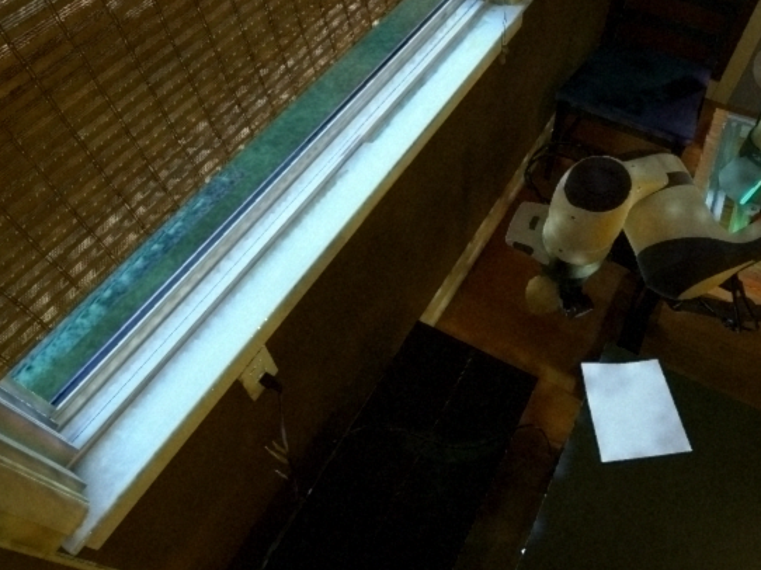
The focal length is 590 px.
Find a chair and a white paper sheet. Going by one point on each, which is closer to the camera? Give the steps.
Chair: at (612, 94), depth ≈ 209.9 cm
White paper sheet: at (642, 416), depth ≈ 112.9 cm
Depths: 112.9 < 209.9
Answer: white paper sheet
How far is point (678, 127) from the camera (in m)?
1.997
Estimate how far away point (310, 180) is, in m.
1.147
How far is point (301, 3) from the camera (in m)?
0.844
